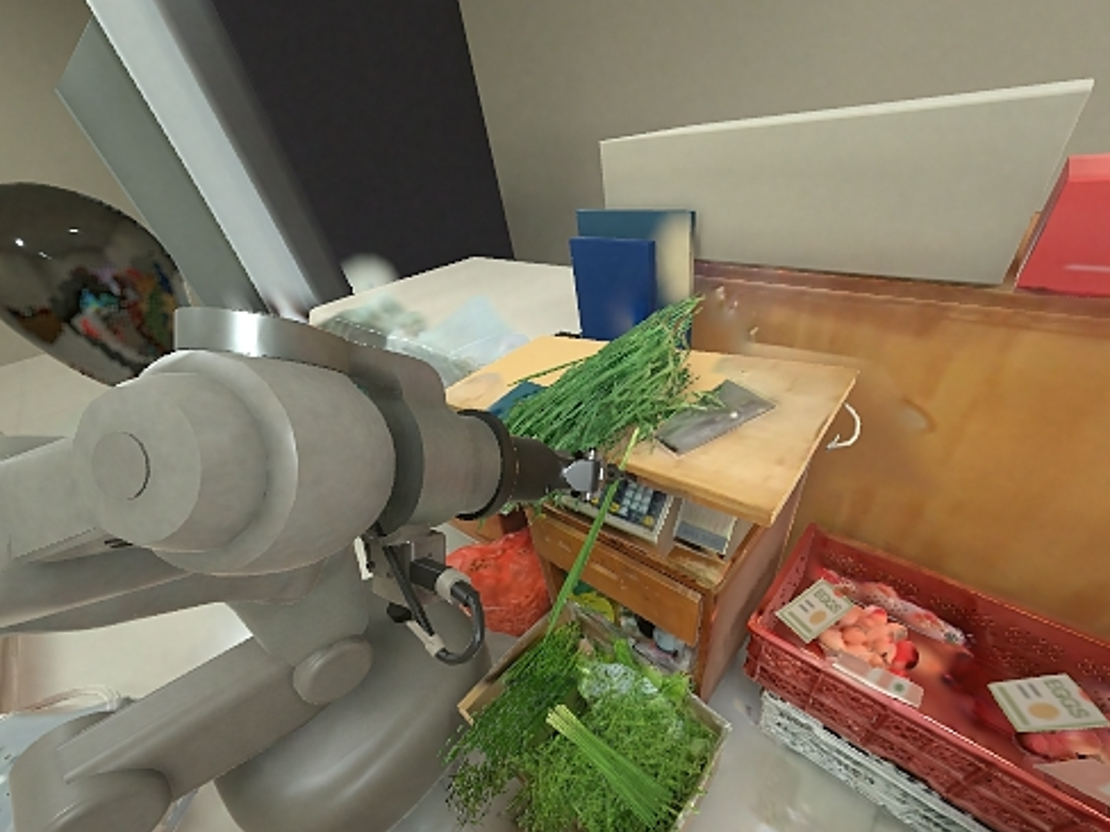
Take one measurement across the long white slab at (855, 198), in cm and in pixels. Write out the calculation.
Physical size ~ 27.1 cm
Endpoints: (845, 107), (864, 274)
Size in the image = sqrt((864 - 845)**2 + (274 - 107)**2) = 168 px
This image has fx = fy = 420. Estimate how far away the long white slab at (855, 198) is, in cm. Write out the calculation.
Distance = focal length * physical size / size in the image = 420 * 27.1 / 168 = 67.8 cm
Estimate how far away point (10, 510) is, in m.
0.15
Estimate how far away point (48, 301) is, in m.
0.46
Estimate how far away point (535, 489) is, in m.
0.30
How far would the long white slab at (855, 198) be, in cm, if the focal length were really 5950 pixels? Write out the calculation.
Distance = focal length * physical size / size in the image = 5950 * 27.1 / 168 = 959.8 cm
